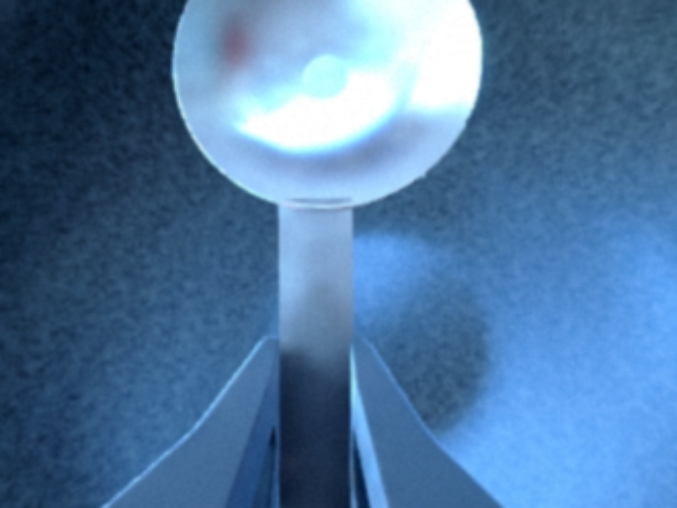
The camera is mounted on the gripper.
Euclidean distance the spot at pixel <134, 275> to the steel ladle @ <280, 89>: 15.6 cm.
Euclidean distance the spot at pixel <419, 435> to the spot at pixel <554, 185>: 21.9 cm.
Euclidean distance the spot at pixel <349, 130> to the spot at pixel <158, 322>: 16.0 cm.
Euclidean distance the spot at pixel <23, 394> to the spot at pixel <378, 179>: 17.1 cm.
